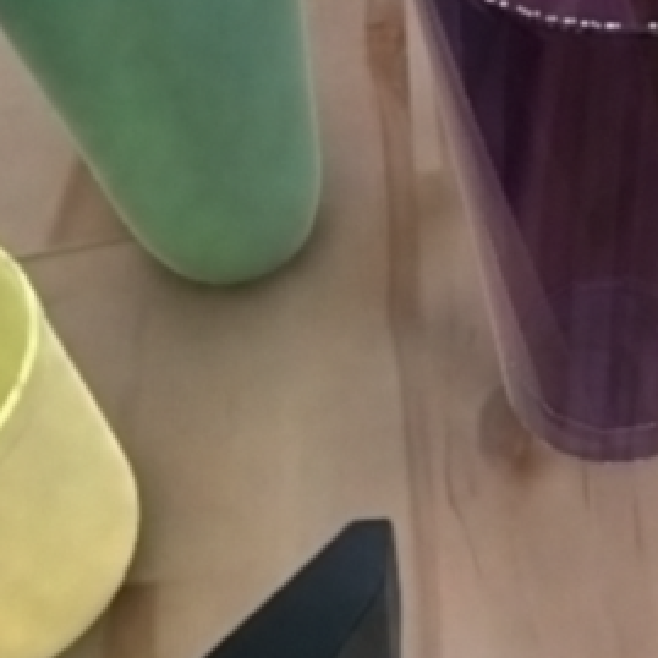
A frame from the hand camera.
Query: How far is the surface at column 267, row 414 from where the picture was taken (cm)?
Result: approximately 33.6 cm
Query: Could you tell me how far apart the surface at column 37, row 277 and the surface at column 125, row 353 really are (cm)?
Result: approximately 4.8 cm
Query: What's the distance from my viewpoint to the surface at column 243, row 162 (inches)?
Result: approximately 12.6 in
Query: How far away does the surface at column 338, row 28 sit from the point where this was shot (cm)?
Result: approximately 44.4 cm
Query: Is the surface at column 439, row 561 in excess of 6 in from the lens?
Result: yes
